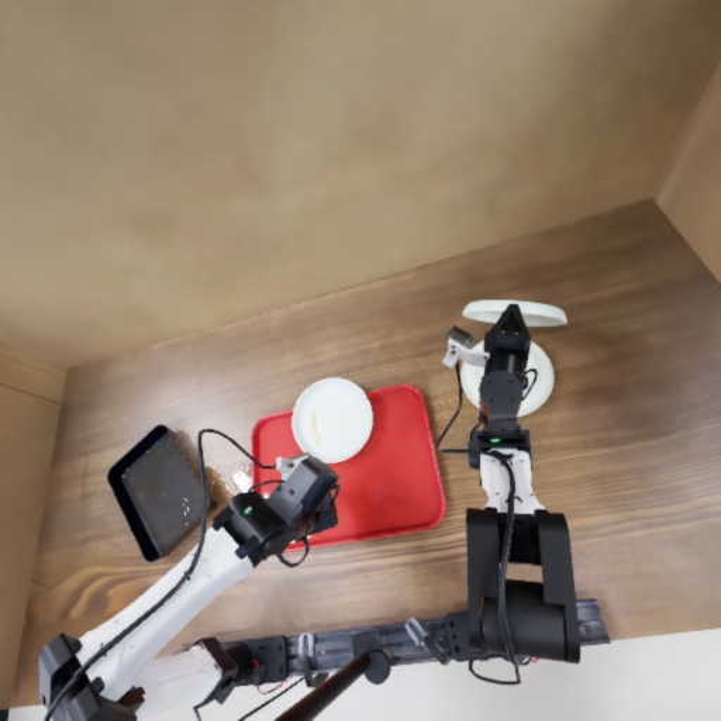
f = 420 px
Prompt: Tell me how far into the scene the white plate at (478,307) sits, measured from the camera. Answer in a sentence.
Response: The depth of the white plate at (478,307) is 73.8cm.

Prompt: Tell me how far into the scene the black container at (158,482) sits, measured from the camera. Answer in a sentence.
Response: The depth of the black container at (158,482) is 100.4cm.

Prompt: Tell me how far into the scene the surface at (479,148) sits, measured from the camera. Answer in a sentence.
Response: The depth of the surface at (479,148) is 76.1cm.

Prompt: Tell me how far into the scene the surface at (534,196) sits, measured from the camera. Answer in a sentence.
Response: The depth of the surface at (534,196) is 88.8cm.

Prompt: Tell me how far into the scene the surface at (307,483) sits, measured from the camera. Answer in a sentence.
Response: The depth of the surface at (307,483) is 58.1cm.

